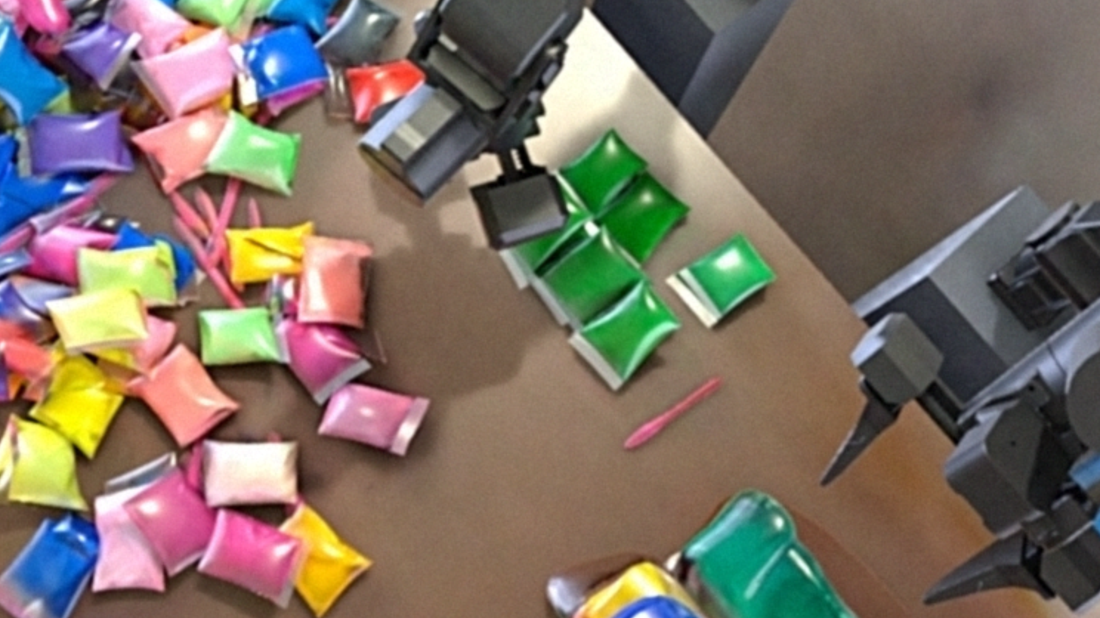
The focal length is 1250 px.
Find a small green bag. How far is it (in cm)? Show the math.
Position in the image: (719, 293)
Endpoints: (698, 296), (756, 254)
Apparent size = √((756 − 698)² + (296 − 254)²) = 72 px
True size ≈ 6.2 cm
Depth = focal length × true size / apparent size = 1250 × 6.2 / 72 = 107.6 cm
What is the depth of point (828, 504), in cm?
103.5
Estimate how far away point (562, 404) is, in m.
1.01
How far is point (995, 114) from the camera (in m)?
1.91
